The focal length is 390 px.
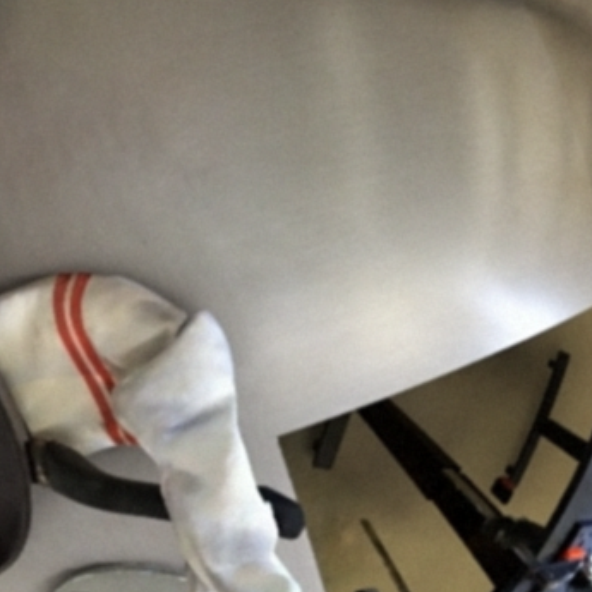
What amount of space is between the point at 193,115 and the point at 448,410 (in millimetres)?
1446

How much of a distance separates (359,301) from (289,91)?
165mm

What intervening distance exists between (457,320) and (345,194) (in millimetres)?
138

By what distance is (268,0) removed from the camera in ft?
0.842

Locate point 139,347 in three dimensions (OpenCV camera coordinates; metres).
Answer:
(-0.099, 0.032, 0.233)

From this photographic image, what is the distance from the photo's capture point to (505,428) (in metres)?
1.491

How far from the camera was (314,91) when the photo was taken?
0.272m

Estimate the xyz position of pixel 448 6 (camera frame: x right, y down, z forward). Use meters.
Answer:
(0.158, -0.275, 0.286)

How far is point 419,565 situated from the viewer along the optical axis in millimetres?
1520

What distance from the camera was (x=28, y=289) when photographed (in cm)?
22.9

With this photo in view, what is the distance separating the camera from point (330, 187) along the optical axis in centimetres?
28.2

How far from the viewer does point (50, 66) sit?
0.228 metres

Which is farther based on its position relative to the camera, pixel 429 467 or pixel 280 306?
pixel 429 467

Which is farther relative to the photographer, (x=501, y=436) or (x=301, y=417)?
(x=501, y=436)

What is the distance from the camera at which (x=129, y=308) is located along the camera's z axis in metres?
0.234

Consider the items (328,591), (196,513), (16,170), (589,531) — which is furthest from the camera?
(328,591)

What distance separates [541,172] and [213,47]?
305 millimetres
